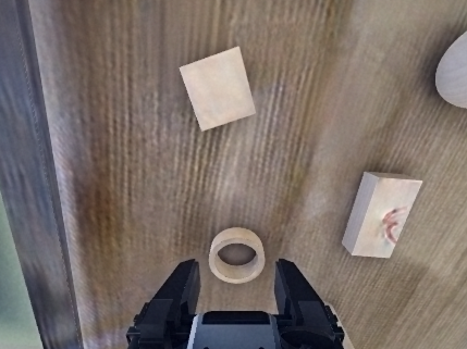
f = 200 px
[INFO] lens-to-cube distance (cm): 9.3
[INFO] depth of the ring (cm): 15.7
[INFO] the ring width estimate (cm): 4.0
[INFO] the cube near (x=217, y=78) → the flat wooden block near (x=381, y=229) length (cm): 14.2
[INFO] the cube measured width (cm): 2.9
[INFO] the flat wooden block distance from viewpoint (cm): 13.9
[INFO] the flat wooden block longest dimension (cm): 6.1
